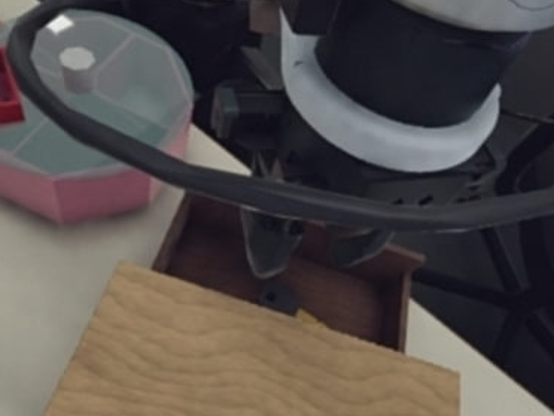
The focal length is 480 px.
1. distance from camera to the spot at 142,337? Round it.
0.18 m
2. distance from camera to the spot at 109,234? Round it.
0.28 m
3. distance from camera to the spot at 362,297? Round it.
0.28 m
